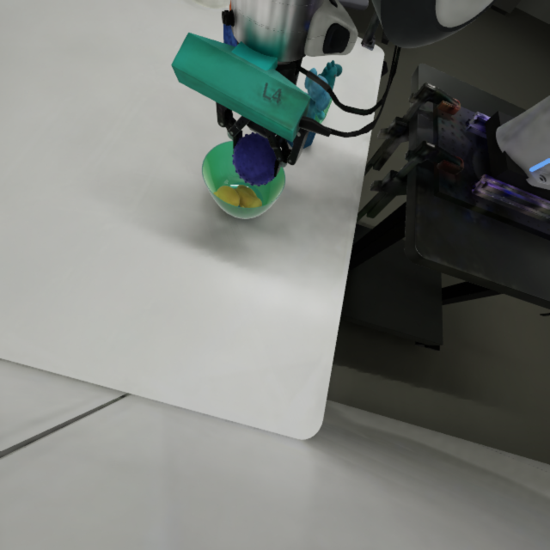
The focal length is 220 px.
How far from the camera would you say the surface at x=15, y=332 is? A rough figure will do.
13 inches

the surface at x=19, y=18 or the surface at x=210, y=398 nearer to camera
The surface at x=210, y=398

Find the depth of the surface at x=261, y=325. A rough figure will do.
16 inches

